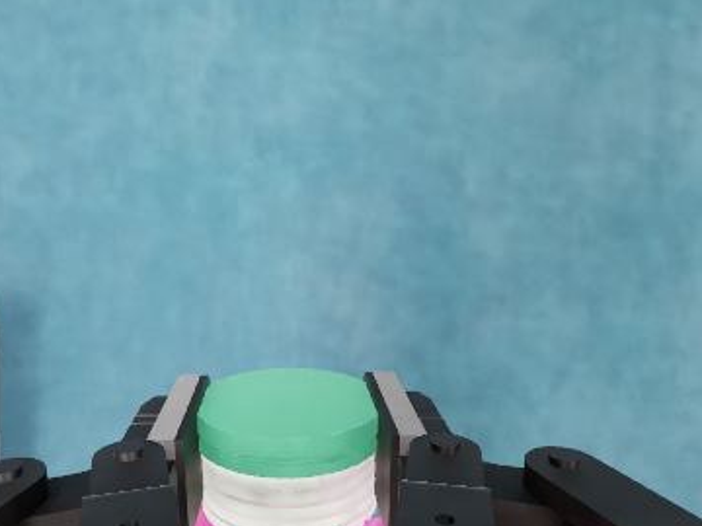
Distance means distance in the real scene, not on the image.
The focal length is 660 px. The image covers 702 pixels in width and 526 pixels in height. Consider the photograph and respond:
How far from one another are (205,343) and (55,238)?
7.6cm

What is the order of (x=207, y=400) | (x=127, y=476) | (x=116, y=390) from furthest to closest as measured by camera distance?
(x=116, y=390)
(x=207, y=400)
(x=127, y=476)

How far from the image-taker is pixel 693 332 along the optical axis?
0.930 ft

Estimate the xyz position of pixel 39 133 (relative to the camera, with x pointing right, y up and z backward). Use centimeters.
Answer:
(-12.9, 5.3, -26.8)

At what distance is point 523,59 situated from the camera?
0.281 metres

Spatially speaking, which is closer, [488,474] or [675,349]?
[488,474]

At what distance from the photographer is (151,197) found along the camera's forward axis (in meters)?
0.270

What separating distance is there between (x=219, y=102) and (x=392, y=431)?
19.2cm

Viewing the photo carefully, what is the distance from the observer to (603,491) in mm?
98

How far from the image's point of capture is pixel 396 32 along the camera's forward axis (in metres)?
0.278

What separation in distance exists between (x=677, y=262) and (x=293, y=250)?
0.158 metres

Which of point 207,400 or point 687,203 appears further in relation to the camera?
point 687,203

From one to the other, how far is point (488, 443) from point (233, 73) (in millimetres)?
187

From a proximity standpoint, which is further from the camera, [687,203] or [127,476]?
[687,203]

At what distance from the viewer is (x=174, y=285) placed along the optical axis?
10.64 inches

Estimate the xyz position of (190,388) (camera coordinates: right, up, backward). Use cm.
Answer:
(-3.5, -2.7, -13.8)

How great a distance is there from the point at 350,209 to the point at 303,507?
0.546 ft

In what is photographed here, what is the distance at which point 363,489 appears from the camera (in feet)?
0.435

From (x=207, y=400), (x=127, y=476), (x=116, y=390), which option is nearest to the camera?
(x=127, y=476)

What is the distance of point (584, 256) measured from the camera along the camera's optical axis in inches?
11.07

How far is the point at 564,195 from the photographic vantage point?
281 mm

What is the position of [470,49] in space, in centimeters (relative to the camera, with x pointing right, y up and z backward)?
(4.7, 8.5, -27.9)

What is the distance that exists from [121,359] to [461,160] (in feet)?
0.536
